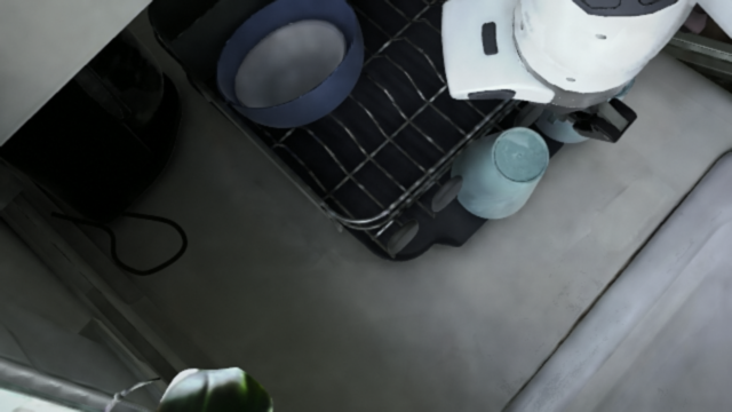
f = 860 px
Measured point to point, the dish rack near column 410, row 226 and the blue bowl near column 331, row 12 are 0.291 m apart.
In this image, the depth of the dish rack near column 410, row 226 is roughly 0.817 m.
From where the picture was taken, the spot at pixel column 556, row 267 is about 0.918 m away.
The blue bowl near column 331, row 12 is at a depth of 0.965 m.
